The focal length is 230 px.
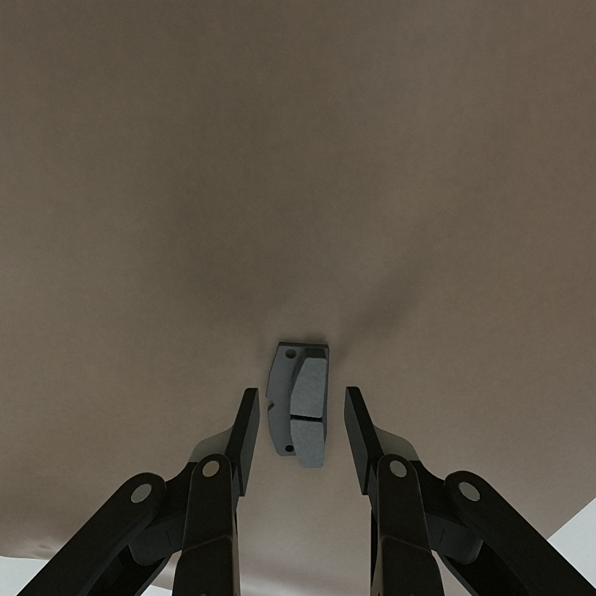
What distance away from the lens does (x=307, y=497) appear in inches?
7.24

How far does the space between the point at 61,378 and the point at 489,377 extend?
28.3cm

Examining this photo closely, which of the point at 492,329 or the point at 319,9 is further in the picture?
the point at 492,329

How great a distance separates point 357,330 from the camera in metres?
0.141

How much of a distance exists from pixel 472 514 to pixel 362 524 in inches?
7.40

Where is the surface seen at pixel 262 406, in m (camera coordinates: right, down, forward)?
(-0.024, 0.075, 0.158)

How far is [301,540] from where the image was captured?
20.0 cm

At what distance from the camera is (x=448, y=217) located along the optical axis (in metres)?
0.121

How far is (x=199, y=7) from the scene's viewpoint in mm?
97

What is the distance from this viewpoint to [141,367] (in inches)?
5.87

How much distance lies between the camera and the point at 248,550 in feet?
0.667

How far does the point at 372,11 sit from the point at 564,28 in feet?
0.275

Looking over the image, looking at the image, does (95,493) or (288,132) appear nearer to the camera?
(288,132)

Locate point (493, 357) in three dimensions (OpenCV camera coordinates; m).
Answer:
(0.125, 0.038, 0.146)

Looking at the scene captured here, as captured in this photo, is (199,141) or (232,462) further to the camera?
(199,141)

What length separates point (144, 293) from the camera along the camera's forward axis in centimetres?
13.4

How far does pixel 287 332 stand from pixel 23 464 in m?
0.232

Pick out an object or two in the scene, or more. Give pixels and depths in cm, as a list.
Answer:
- dark grey curved block (301, 423): 14.1 cm
